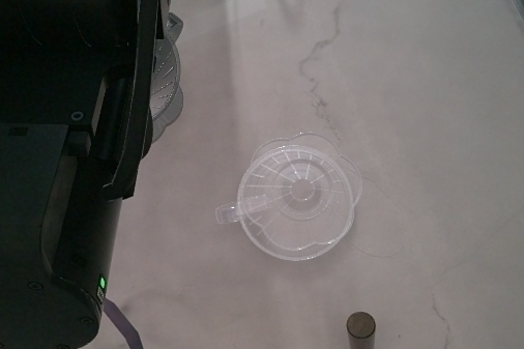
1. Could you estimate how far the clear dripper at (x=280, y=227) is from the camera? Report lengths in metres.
0.537 m
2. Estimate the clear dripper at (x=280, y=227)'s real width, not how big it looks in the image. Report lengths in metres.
0.095 m
